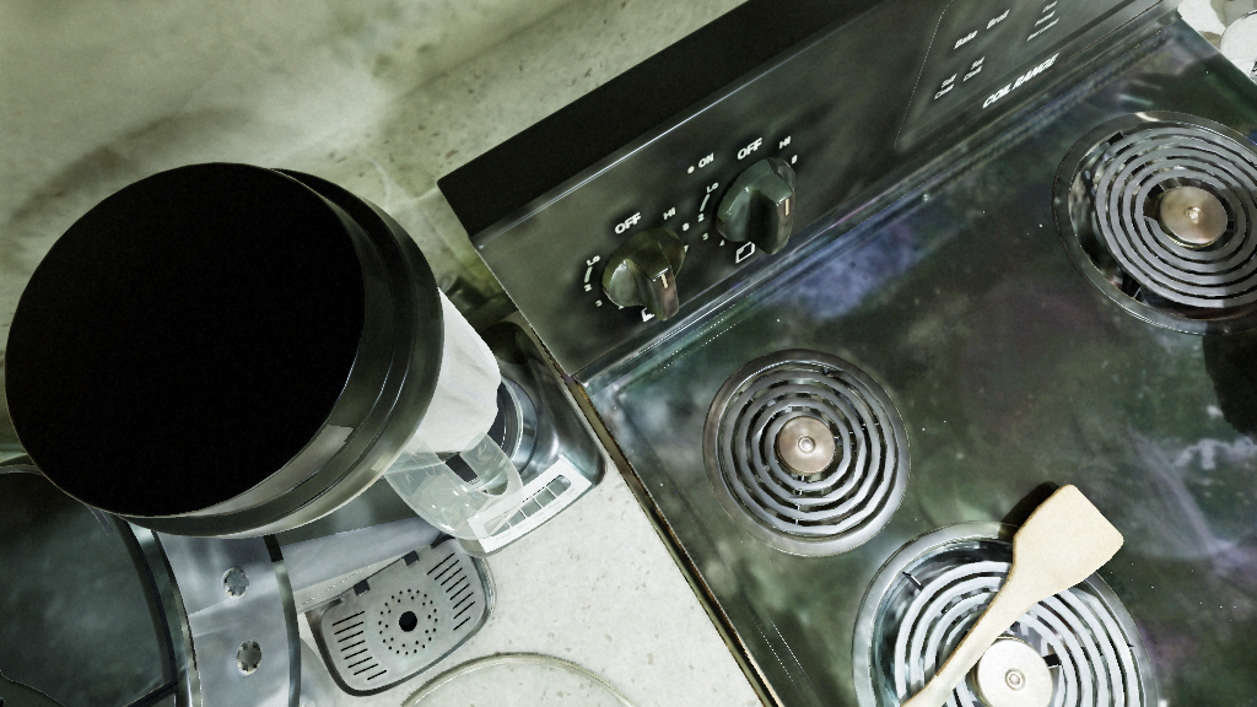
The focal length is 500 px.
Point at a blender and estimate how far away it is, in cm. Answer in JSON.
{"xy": [242, 320], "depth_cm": 16.2}
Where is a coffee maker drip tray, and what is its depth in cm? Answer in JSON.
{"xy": [376, 626], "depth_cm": 47.0}
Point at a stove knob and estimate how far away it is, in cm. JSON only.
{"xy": [772, 197], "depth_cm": 25.2}
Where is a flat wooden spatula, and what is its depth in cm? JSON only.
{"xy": [1068, 535], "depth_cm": 42.6}
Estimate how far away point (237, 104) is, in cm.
21.4
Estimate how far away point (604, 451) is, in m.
0.517
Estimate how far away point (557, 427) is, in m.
0.435
